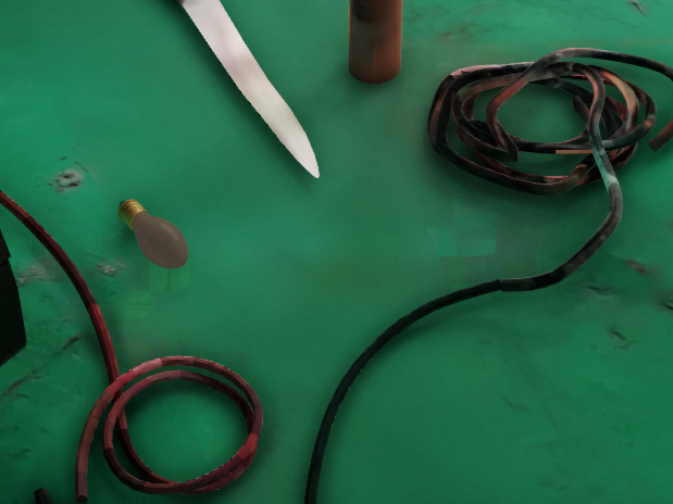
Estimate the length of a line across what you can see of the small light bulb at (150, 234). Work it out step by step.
True span: about 1.8 cm
Endpoints: (139, 246), (165, 220)
Span in pixels = sqrt((165 - 139)^2 + (246 - 220)^2) = 37 px
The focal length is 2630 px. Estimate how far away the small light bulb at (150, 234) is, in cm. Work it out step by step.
Depth = focal length * true span / span in pixels = 2630 * 1.8 / 37 = 127.9 cm
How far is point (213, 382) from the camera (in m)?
1.210
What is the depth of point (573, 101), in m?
1.344
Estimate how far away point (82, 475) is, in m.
1.170
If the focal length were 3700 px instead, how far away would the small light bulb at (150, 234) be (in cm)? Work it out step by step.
Depth = focal length * true span / span in pixels = 3700 * 1.8 / 37 = 180.0 cm
